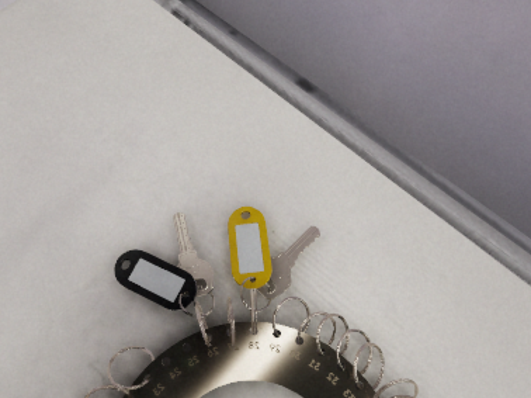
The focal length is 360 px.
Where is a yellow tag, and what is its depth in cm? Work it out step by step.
Location: (246, 249)
Edge pixels: (230, 250), (268, 245)
Apparent size = √((268 - 230)² + (250 - 245)²) = 38 px
True size ≈ 2.1 cm
Depth = focal length × true size / apparent size = 360 × 2.1 / 38 = 19.9 cm
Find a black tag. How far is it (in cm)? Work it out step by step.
Location: (155, 287)
Edge pixels: (117, 260), (195, 299)
Apparent size = √((195 - 117)² + (299 - 260)²) = 87 px
True size ≈ 4.9 cm
Depth = focal length × true size / apparent size = 360 × 4.9 / 87 = 20.3 cm
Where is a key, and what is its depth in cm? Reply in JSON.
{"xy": [280, 265], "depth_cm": 19.7}
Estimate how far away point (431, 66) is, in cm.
22.9
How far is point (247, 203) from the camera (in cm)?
21.5
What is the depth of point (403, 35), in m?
0.228
